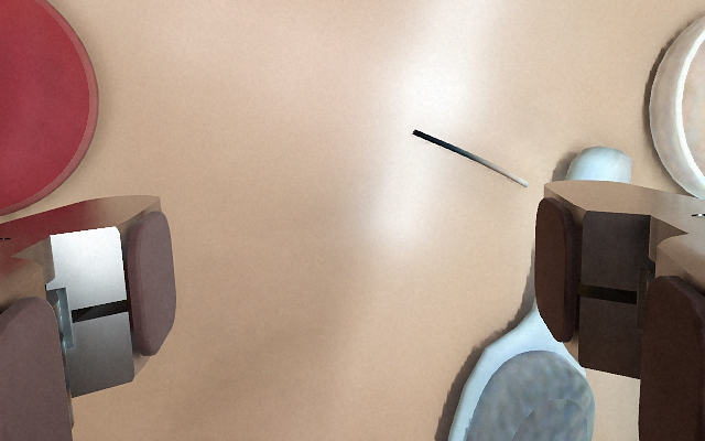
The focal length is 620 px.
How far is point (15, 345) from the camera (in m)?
0.07
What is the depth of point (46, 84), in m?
0.23
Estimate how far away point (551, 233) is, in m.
0.14
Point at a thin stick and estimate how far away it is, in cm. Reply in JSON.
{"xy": [480, 161], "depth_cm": 26.9}
